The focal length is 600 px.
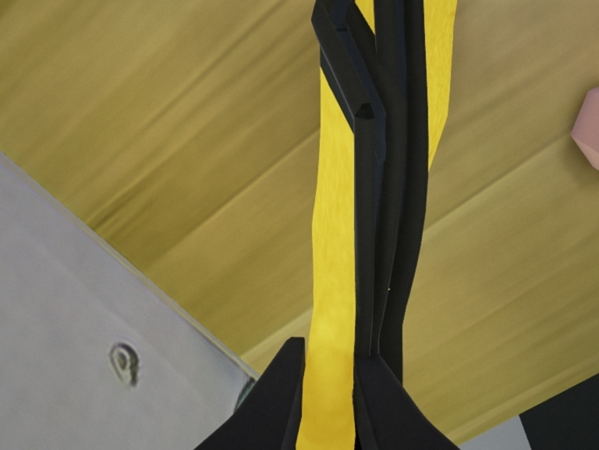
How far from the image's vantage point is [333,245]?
0.359 ft

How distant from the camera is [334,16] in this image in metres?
0.117

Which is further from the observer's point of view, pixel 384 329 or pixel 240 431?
pixel 384 329

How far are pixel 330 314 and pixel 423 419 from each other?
31mm

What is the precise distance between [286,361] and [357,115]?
0.041 meters

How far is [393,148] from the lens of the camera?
0.096 meters

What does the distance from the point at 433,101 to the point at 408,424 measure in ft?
0.517

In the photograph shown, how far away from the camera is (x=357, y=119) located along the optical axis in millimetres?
93

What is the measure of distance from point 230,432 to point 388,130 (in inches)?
2.02

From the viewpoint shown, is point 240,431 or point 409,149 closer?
point 240,431

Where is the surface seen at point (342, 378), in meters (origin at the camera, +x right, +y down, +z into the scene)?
(0.007, 0.026, 0.100)

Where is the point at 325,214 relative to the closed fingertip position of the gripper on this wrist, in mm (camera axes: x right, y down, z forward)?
(0, -28, 2)

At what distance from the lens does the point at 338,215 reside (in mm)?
109

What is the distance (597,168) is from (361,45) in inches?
9.05

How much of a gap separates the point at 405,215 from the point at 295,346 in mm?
30

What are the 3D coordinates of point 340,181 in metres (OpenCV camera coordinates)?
(0.007, -0.008, 0.109)

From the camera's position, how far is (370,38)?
100 millimetres

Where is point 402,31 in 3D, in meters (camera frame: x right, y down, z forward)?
(0.017, -0.032, 0.100)

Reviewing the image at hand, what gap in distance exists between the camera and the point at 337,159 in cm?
10.9

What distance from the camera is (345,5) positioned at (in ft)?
0.410

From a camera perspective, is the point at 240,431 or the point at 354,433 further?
the point at 354,433

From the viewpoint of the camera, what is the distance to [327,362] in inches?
4.01

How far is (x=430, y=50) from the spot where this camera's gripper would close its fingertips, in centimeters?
12.7

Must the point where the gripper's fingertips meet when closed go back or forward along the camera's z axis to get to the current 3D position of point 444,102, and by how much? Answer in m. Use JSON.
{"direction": "forward", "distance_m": 0.114}
